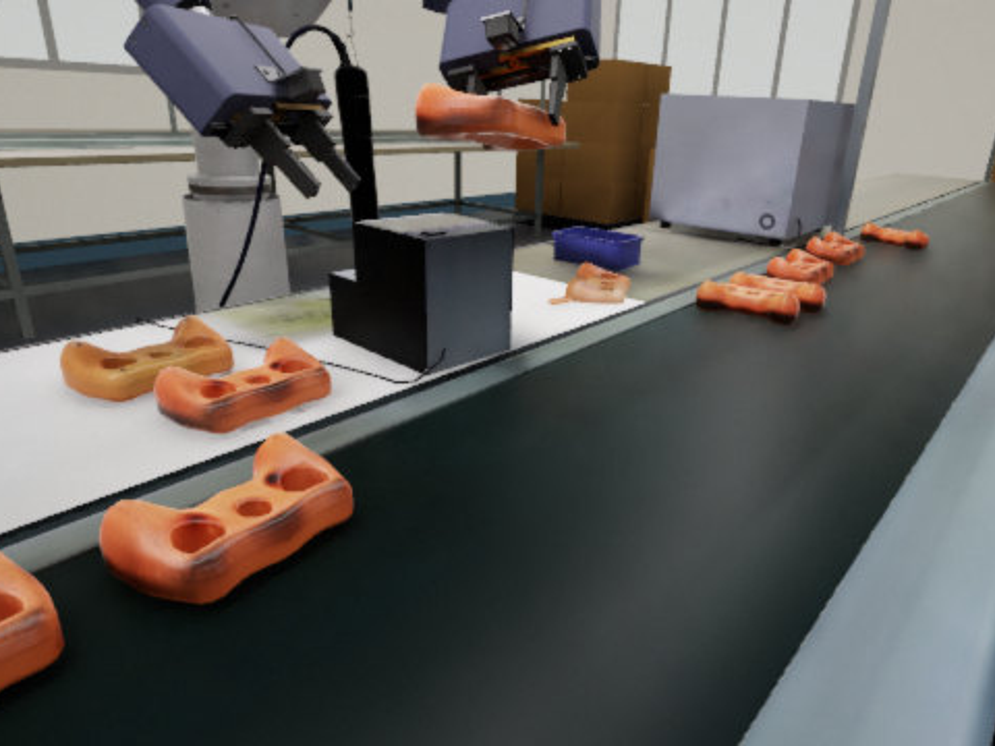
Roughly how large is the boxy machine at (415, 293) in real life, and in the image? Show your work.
Physical size ~ 21.3 cm
Endpoints: (330, 293), (512, 293)
Size in the image = 512 - 330 = 182 px
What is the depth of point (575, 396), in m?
0.693
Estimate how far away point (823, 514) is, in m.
0.511
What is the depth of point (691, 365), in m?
0.793
